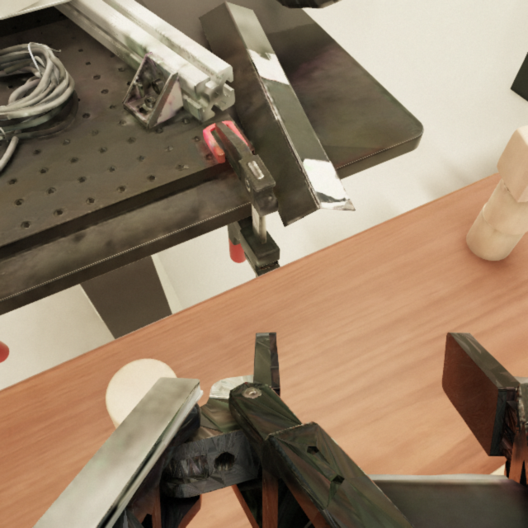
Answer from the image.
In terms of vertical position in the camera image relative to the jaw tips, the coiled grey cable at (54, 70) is further up.
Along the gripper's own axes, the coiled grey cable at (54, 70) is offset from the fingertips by 22.2cm to the left, 12.7cm up and 30.4cm forward.
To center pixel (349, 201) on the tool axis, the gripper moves 3.4cm to the right and 2.0cm up.
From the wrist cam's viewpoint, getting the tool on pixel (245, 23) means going up.
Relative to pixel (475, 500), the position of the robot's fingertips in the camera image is higher.
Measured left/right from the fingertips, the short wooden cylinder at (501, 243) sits 11.3cm to the right.
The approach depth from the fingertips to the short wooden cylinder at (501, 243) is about 13.7cm.
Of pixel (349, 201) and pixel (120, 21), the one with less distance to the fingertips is pixel (349, 201).
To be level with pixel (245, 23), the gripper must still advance 39.9cm.
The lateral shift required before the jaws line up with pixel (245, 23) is 5.5cm to the left.
